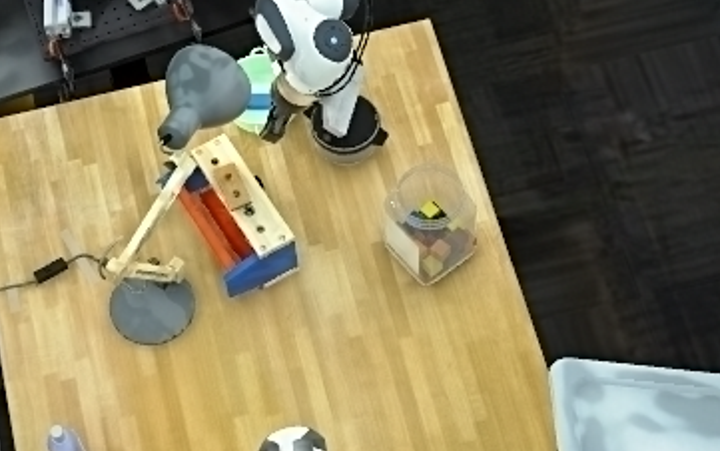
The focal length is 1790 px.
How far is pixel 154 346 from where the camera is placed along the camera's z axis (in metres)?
3.103

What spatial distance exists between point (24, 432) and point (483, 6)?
1.822 metres

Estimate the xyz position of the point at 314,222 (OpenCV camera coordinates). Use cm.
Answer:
(-8.2, -0.5, 321.5)

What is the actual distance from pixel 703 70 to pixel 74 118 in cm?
162.1

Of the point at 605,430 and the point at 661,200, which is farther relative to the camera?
the point at 661,200

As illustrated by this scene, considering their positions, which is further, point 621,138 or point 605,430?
point 621,138

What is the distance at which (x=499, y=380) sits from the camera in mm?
3052

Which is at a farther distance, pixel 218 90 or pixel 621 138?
pixel 621 138

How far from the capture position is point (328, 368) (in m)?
3.073

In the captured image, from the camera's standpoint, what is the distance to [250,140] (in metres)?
3.304

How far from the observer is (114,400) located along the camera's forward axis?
10.024 feet

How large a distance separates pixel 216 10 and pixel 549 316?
1050 mm

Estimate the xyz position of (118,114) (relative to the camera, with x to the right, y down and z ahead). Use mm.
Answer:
(-453, -208, 3343)

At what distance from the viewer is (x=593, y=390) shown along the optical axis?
2693 mm

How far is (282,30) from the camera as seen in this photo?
9.356 ft

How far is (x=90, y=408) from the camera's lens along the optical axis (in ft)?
10.004

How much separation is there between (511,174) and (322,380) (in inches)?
47.56
